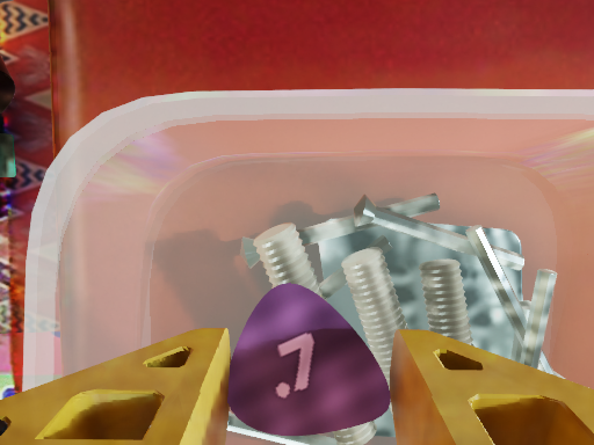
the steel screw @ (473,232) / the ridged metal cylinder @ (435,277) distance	0.012 m
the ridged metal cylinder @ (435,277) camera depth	0.121 m
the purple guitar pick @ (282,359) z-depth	0.096 m
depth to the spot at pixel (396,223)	0.121 m
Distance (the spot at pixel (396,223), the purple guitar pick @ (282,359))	0.041 m
